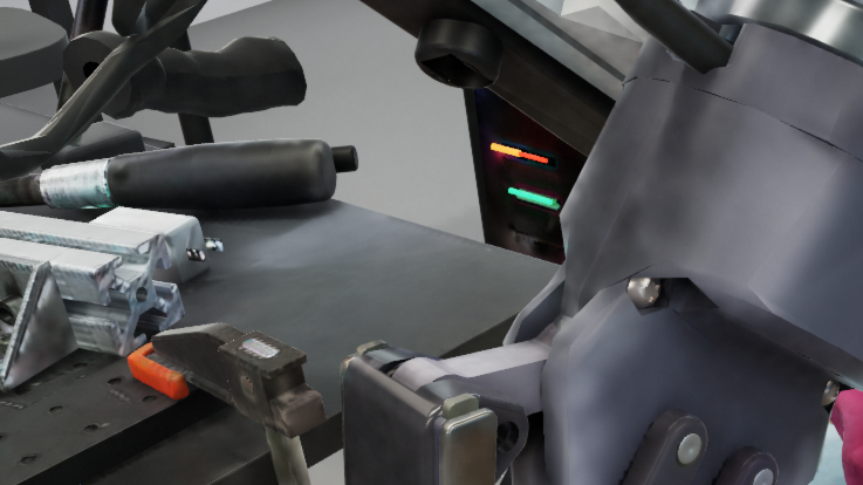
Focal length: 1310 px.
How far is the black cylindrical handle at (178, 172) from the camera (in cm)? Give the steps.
True size ~ 3.2 cm
Opposite edges: (177, 147), (180, 209)
Apparent size = sqrt((180 - 177)**2 + (209 - 147)**2) = 62 px
Depth = focal length * true size / apparent size = 1310 * 3.2 / 62 = 67.6 cm
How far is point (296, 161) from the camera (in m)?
0.677
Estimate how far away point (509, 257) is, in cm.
62.1
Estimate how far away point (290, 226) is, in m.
0.679
